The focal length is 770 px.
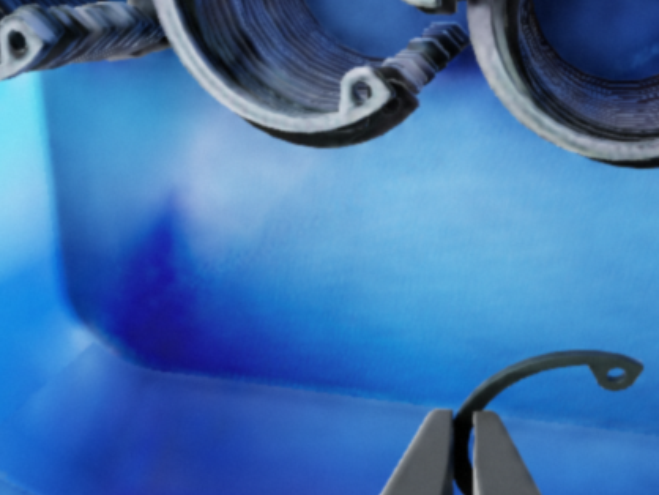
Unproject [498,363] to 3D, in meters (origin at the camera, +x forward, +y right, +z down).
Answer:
(0.153, 0.035, 0.024)

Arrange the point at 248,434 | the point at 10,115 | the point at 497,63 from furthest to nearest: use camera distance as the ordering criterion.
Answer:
the point at 248,434 > the point at 10,115 > the point at 497,63

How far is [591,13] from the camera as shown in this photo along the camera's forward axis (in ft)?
0.382

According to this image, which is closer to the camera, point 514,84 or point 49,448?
point 514,84

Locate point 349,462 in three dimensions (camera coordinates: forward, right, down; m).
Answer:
(0.153, 0.004, 0.043)

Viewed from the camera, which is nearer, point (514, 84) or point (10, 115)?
point (514, 84)

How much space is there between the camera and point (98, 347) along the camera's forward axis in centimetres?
16.6

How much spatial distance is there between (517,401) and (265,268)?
59mm

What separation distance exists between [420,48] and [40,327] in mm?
96

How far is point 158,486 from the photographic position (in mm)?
151

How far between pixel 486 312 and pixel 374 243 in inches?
1.03

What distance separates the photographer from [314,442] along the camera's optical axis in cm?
15.6

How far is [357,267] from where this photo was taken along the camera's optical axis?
0.147m

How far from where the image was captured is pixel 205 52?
3.89 inches

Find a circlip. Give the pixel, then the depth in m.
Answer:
[475,401], 0.104 m

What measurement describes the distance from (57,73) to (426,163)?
65 millimetres

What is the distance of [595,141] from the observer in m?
0.090

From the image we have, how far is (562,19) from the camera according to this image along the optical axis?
0.118 metres
